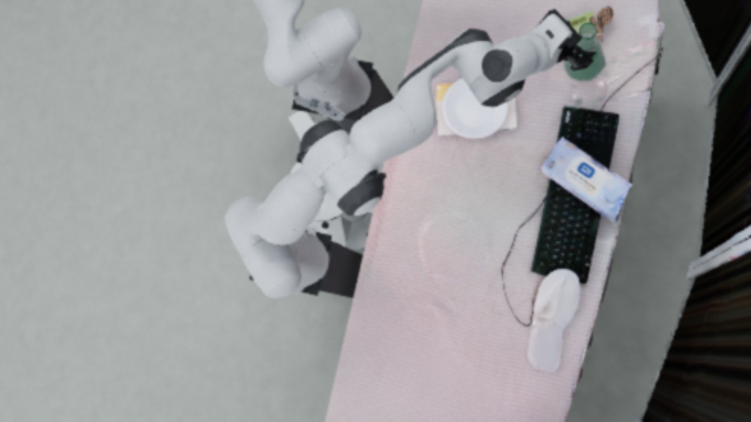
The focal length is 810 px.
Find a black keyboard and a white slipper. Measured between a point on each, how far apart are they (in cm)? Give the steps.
Black keyboard: pixel (573, 243), depth: about 206.5 cm
White slipper: pixel (561, 283), depth: about 204.9 cm
Offset in the image plane: about 10.5 cm
Depth offset = 206.5 - 204.9 = 1.6 cm
Distance = sqrt(offset in the image plane^2 + depth offset^2) = sqrt(10.5^2 + 1.6^2) = 10.6 cm
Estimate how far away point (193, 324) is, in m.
3.08
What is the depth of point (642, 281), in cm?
272.3
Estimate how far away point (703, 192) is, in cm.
272.3
